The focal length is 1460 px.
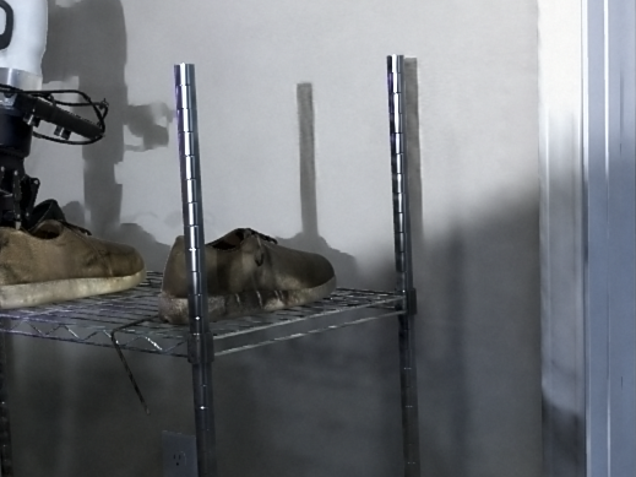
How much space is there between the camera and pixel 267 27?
2099mm

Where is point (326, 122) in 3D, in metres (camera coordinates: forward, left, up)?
(2.048, -0.012, 0.162)

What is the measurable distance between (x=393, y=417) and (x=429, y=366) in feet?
0.33

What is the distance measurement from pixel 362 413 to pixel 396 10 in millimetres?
560

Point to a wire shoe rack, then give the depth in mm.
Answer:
(190, 217), 1603 mm

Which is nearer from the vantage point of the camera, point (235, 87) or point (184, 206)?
point (184, 206)

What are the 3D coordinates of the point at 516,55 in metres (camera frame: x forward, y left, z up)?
(1.842, -0.248, 0.228)

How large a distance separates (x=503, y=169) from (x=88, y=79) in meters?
0.79

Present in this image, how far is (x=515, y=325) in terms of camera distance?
1882mm

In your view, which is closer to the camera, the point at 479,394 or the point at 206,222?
the point at 479,394

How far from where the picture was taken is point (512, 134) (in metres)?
1.86

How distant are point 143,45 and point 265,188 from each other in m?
0.32

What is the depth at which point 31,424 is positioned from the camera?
8.295ft

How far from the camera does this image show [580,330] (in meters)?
1.81

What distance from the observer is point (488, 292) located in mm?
1904

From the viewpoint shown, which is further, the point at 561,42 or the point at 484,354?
the point at 484,354

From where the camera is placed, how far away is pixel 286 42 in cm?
208.0

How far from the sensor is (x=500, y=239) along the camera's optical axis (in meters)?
1.88
